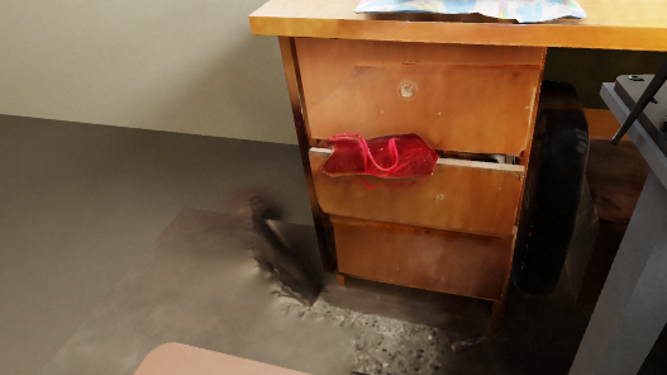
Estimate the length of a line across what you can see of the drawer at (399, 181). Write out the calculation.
Real size ≈ 36.1 cm
Opposite edges: (311, 169), (518, 198)
Size in pixels = √((518 - 311)² + (198 - 169)²) = 209 px
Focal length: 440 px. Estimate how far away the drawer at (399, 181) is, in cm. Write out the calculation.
Distance from the camera = focal length · real size / size in pixels = 440 · 36.1 / 209 = 76.0 cm
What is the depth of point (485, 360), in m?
0.964
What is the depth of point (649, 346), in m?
0.436
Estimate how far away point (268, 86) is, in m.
1.557
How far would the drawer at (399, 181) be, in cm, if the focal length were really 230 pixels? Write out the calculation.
Distance from the camera = focal length · real size / size in pixels = 230 · 36.1 / 209 = 39.7 cm
